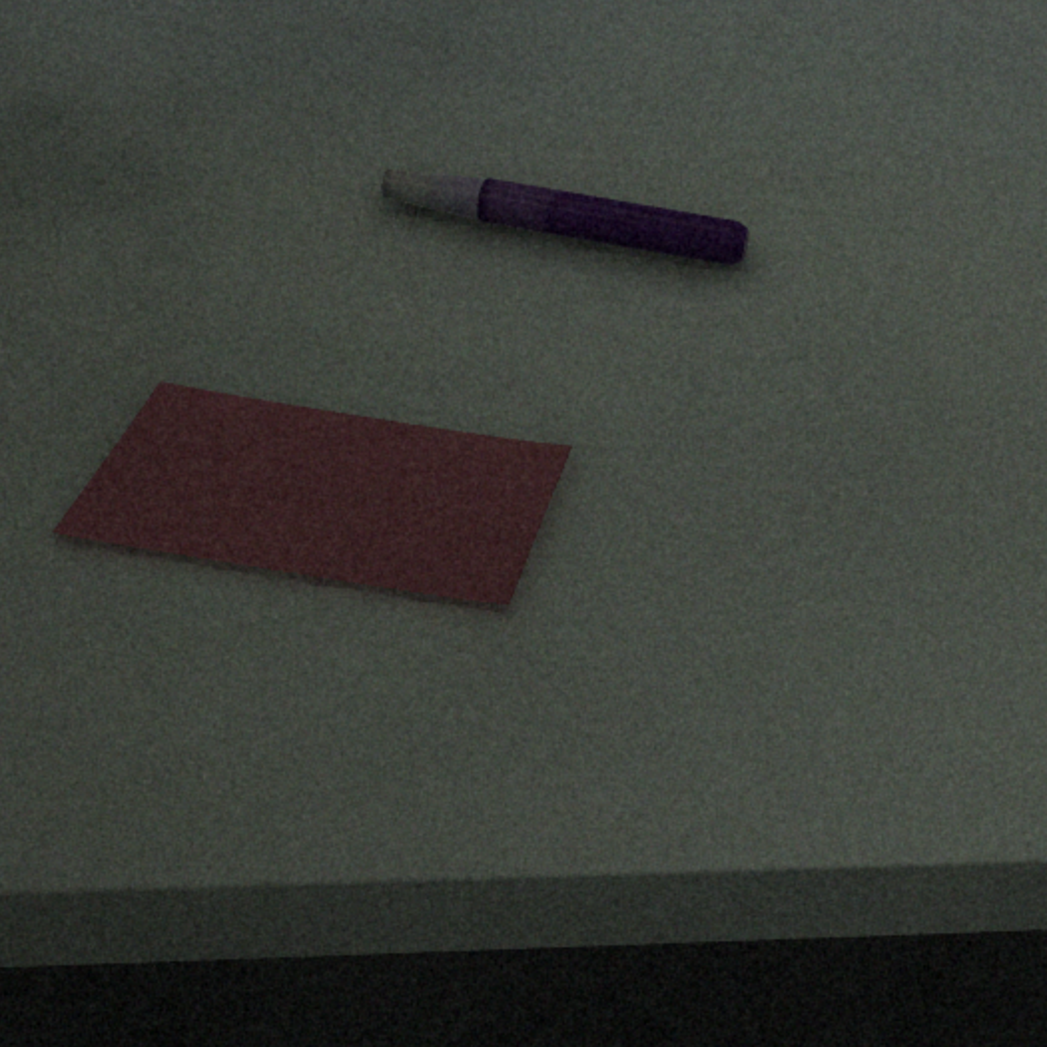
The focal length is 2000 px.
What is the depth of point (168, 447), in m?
0.563
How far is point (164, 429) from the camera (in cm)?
56.9
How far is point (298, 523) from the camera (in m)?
0.539
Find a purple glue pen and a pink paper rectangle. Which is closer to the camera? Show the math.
Purple glue pen: at (589, 224), depth ≈ 67.8 cm
Pink paper rectangle: at (425, 539), depth ≈ 53.8 cm
Comparison: 53.8 < 67.8
Closer: pink paper rectangle
